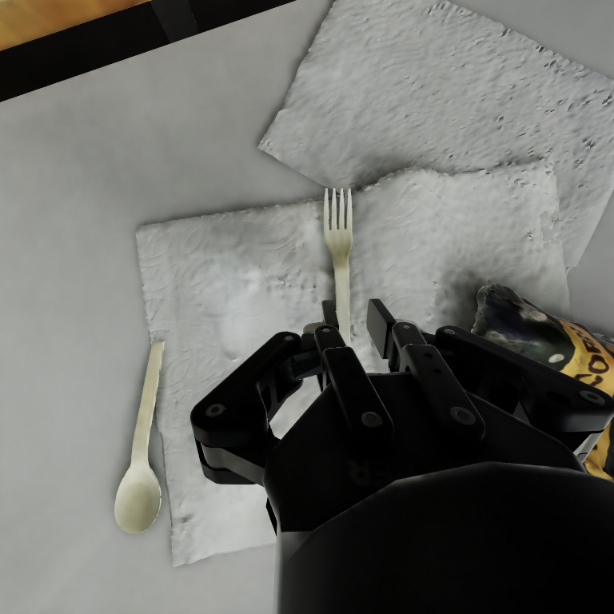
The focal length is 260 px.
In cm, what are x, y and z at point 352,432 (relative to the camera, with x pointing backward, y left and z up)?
(-6.8, -1.2, -3.3)

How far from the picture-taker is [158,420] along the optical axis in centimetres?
20.8

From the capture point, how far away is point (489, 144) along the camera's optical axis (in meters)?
0.215

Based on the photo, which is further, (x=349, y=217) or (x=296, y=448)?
(x=349, y=217)

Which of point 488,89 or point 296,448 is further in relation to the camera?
point 488,89

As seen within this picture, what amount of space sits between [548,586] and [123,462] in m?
0.271

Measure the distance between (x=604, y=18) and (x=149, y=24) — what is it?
5.486 feet

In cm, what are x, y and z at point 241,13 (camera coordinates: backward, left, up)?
(-115.4, 29.1, 131.2)

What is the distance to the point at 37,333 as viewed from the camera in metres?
0.213

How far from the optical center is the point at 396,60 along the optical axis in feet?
0.706

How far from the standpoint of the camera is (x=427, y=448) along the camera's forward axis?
69 mm

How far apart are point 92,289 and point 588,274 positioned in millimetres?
414

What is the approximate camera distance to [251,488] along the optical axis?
0.209m

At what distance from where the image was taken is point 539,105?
219mm

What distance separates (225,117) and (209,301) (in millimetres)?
157

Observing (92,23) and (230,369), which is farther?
(92,23)

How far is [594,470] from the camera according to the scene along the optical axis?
0.485ft
